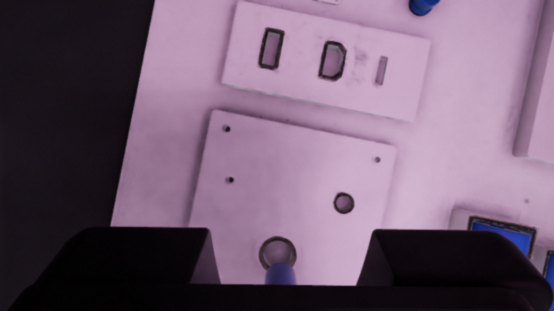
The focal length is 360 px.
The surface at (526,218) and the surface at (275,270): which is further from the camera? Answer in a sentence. The farther one is the surface at (526,218).
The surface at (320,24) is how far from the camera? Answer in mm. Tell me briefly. Roughly 208 mm from the viewpoint.
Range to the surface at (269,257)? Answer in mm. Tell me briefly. 219 mm.
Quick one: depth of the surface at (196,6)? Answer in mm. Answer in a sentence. The surface at (196,6) sits about 216 mm away.
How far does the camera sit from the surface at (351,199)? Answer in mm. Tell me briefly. About 210 mm from the camera.
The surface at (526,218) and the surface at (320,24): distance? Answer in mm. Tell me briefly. Around 172 mm, point to point.
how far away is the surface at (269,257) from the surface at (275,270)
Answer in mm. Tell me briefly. About 47 mm.
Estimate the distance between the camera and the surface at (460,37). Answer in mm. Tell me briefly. 217 mm from the camera.
